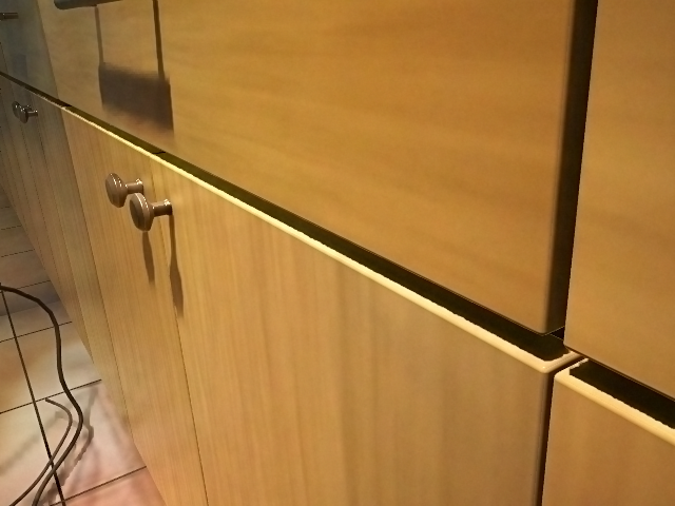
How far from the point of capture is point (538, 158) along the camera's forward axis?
0.160 metres

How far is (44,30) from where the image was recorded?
0.757 metres

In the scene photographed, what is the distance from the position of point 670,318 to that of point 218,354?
364 millimetres

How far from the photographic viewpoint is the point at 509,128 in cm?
16.5

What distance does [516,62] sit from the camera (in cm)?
15.8

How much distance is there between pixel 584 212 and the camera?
0.152 metres

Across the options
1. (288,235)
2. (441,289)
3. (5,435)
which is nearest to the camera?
(441,289)

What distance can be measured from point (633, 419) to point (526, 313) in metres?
0.039

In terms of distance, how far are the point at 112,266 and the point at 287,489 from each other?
1.519 feet

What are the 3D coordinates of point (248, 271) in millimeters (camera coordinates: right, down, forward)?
(-53, 11, 361)

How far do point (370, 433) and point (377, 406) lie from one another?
20 mm

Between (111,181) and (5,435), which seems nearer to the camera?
(111,181)

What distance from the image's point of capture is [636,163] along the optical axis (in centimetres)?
13.7

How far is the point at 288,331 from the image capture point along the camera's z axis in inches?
13.07

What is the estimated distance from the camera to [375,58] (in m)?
0.208

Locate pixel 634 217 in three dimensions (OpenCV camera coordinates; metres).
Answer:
(0.069, -0.008, 0.141)

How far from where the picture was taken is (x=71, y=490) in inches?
42.37

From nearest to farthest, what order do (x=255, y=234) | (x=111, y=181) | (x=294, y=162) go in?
(x=294, y=162) → (x=255, y=234) → (x=111, y=181)

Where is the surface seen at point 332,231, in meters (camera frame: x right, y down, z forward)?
(-0.002, -0.009, 0.263)

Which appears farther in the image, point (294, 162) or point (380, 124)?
point (294, 162)

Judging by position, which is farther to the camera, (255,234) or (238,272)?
(238,272)

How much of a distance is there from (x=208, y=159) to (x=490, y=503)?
25.4cm

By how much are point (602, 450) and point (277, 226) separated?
19.1 cm
